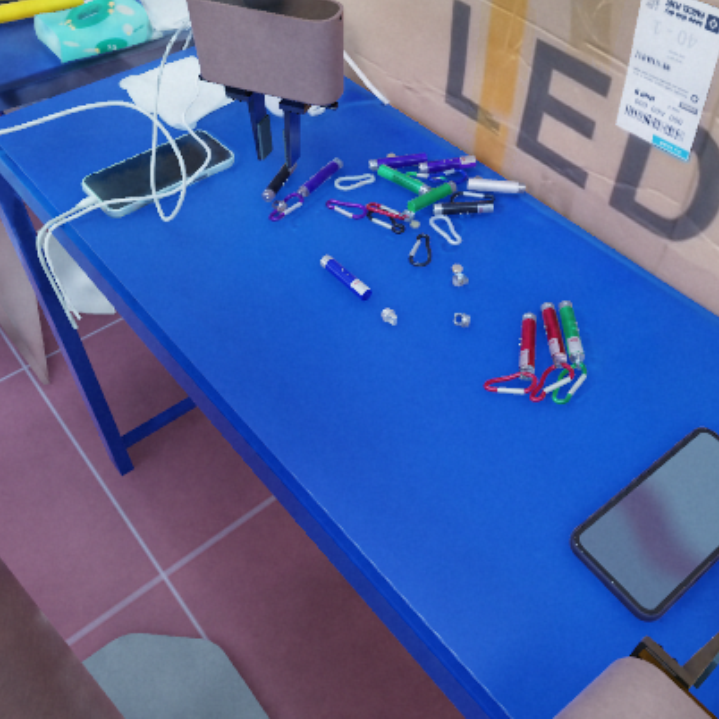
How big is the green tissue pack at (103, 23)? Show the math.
Actual span ≈ 13.5 cm
Edges: (45, 43), (144, 10)
Apparent span = √((144 - 45)² + (43 - 10)²) = 104 px
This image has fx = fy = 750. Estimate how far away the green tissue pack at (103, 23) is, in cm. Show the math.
Depth = focal length × actual span / apparent span = 750 × 13.5 / 104 = 97.4 cm
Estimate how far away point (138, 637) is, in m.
1.215
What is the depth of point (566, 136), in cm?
73.1
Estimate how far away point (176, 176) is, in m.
0.792
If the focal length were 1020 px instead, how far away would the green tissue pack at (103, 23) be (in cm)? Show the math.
Depth = focal length × actual span / apparent span = 1020 × 13.5 / 104 = 132.4 cm
